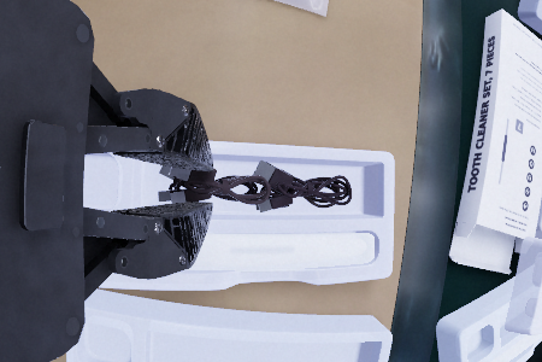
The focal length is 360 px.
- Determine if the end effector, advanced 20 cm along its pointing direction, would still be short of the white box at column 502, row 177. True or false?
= False
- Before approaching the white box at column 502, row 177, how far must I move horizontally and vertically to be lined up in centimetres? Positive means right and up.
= 22.6, 0.8
